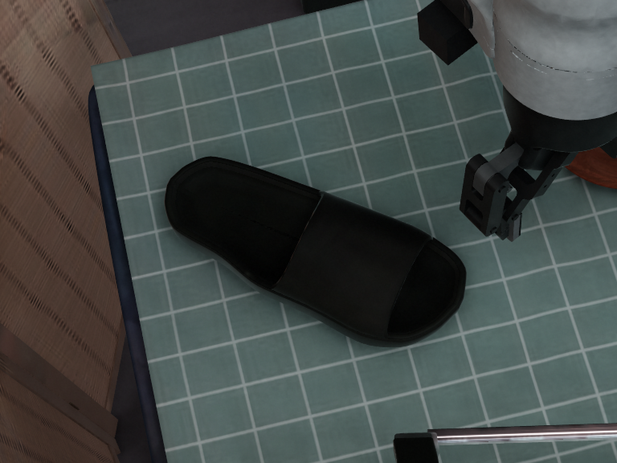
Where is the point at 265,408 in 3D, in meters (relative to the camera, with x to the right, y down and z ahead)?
(-0.036, 0.149, 0.907)

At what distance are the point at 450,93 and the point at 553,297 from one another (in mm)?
211

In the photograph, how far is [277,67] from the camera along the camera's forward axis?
1.016 m

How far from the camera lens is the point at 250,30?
103.2 cm

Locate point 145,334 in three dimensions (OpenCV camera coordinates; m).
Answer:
(-0.141, 0.089, 0.935)

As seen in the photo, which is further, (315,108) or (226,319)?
(315,108)

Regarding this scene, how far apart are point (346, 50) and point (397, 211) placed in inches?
6.64

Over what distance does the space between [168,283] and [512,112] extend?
0.433 m

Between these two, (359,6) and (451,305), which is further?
(359,6)

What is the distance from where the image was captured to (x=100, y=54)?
4.703ft

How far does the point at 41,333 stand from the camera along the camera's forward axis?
129.5 cm

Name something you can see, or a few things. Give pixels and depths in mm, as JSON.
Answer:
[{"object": "shoe rack", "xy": [410, 453], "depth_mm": 522}, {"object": "black slipper", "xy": [304, 234], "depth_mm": 881}]

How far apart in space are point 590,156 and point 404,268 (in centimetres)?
20.8

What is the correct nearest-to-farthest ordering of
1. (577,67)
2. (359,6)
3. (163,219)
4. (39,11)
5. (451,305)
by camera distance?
(577,67)
(451,305)
(163,219)
(359,6)
(39,11)

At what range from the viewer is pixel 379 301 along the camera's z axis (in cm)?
88.3

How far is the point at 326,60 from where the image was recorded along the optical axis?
1016 millimetres

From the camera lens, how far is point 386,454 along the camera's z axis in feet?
2.912

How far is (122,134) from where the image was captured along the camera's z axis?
1.003m
